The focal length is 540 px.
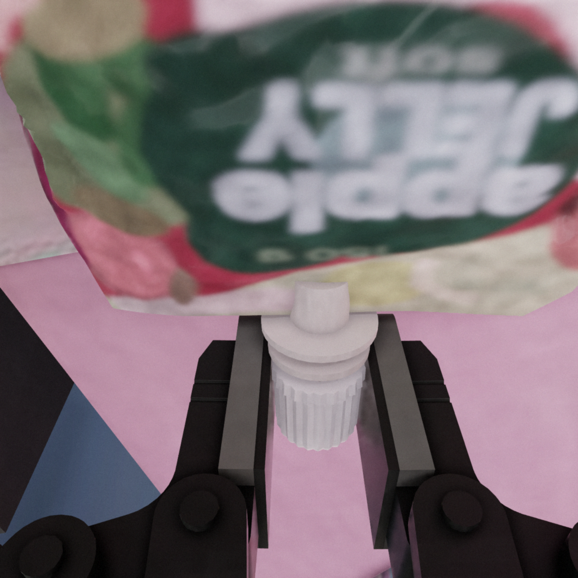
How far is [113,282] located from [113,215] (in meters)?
0.018

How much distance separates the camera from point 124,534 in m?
0.073

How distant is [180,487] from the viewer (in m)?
0.073

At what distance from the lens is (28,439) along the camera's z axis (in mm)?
337

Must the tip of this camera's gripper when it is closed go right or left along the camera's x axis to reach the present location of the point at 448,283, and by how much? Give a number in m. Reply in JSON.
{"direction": "right", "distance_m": 0.020}

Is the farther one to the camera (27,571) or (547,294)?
(547,294)

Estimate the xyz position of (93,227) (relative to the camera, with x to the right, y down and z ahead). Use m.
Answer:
(-0.028, -0.009, 0.077)

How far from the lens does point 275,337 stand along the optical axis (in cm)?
8.8

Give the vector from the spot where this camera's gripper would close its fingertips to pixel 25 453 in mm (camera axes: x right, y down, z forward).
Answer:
(-167, 84, 225)

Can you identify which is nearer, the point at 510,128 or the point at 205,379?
the point at 510,128

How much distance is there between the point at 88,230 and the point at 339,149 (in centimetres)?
3.9

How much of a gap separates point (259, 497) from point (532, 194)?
0.057m

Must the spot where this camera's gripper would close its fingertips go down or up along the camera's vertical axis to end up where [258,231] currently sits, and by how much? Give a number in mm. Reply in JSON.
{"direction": "up", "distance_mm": 24}

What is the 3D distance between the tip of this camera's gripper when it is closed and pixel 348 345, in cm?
2.2

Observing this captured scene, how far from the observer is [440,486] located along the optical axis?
73 millimetres

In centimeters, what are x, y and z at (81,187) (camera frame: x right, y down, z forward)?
(-2.7, -1.3, 7.1)

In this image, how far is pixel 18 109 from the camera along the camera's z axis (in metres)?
0.061

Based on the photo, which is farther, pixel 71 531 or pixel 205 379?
pixel 205 379

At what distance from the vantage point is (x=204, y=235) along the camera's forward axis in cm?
7.2

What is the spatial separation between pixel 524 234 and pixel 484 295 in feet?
0.047

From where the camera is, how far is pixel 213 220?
0.070m

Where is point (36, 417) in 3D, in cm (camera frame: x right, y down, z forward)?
(-16.2, 8.3, 34.9)

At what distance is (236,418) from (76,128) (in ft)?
0.154

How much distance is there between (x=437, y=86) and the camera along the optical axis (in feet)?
0.189

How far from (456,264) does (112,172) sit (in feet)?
0.168
